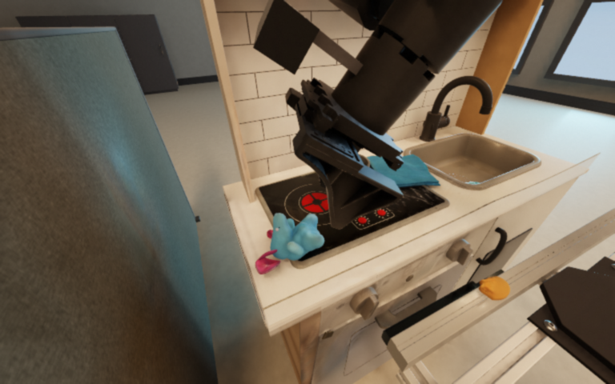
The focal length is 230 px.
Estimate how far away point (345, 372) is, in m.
0.45
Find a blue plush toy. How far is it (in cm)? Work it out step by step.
Pixel: (284, 240)
Opposite edges: (274, 215), (294, 260)
Size in the image = √((294 - 274)² + (260 - 215)²) = 49 px
Real size ≈ 6.1 cm
Depth = focal length × real size / size in the image = 230 × 6.1 / 49 = 28.6 cm
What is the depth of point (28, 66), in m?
0.24
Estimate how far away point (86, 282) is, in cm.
23.2
